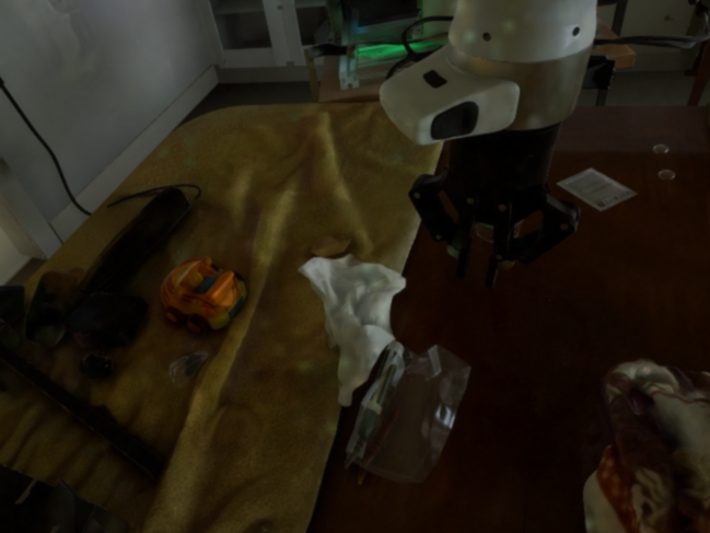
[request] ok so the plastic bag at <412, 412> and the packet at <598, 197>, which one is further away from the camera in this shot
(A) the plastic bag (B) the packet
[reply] (B)
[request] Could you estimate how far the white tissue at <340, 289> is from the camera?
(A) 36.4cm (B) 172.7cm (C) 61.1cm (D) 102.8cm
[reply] (C)
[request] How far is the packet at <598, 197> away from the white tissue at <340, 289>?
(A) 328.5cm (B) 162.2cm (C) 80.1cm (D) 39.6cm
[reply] (D)
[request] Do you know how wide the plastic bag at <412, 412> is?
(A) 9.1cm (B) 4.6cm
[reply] (A)
